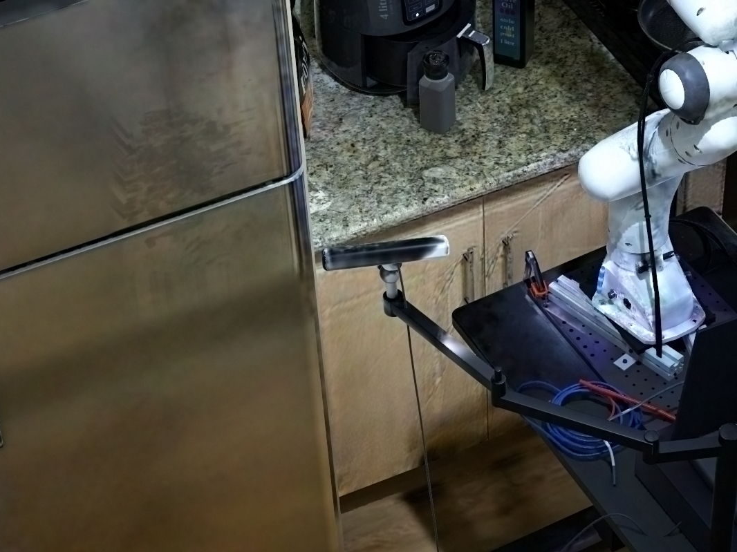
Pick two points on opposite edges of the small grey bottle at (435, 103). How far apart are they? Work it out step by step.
Real size ≈ 7.3 cm
Endpoints: (419, 104), (454, 102)
Size in pixels = √((454 - 419)² + (104 - 102)²) = 35 px
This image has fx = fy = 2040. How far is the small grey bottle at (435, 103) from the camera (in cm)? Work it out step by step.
Distance = focal length × real size / size in pixels = 2040 × 7.3 / 35 = 425.5 cm
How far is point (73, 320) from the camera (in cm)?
363.1
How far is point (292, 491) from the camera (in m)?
4.172
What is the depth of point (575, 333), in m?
3.874
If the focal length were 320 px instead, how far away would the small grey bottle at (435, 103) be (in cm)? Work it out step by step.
Distance = focal length × real size / size in pixels = 320 × 7.3 / 35 = 66.7 cm
